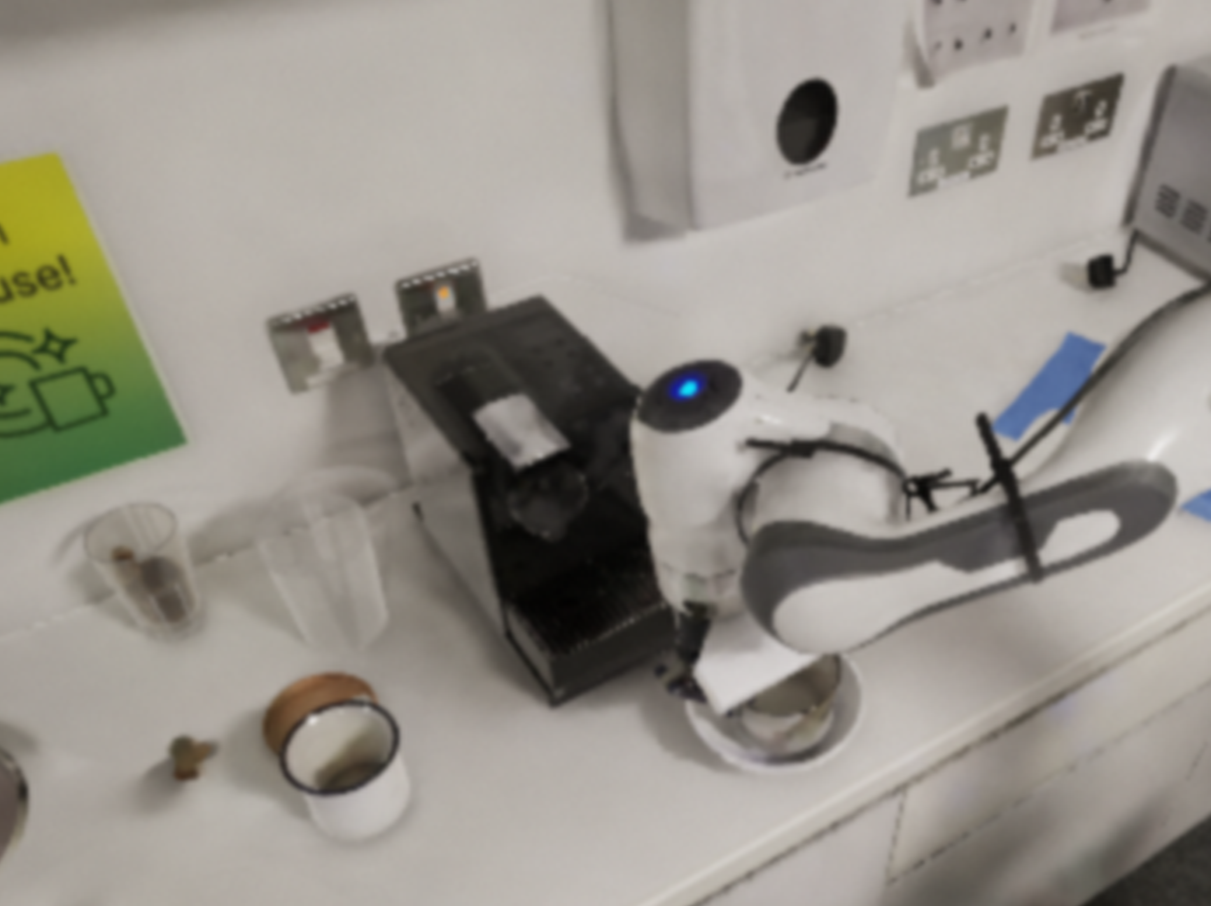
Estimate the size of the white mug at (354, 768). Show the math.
Actual size: about 11.5 cm
Edges: (311, 710), (393, 821)
Apparent size = sqrt((393 - 311)^2 + (821 - 710)^2) = 138 px
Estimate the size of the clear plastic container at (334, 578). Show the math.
Actual size: about 15.3 cm
Edges: (305, 493), (334, 653)
Apparent size = sqrt((334 - 305)^2 + (653 - 493)^2) = 163 px
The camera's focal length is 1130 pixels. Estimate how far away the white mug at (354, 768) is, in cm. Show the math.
Depth = focal length * actual size / apparent size = 1130 * 11.5 / 138 = 94.2 cm
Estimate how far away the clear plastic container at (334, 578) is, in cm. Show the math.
Depth = focal length * actual size / apparent size = 1130 * 15.3 / 163 = 106.1 cm
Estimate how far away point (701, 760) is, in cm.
101.1
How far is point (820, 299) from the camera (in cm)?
142.5
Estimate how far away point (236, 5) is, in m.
0.865
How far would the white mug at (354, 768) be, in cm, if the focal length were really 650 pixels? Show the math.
Depth = focal length * actual size / apparent size = 650 * 11.5 / 138 = 54.2 cm
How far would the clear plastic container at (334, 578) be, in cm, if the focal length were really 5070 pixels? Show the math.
Depth = focal length * actual size / apparent size = 5070 * 15.3 / 163 = 475.9 cm
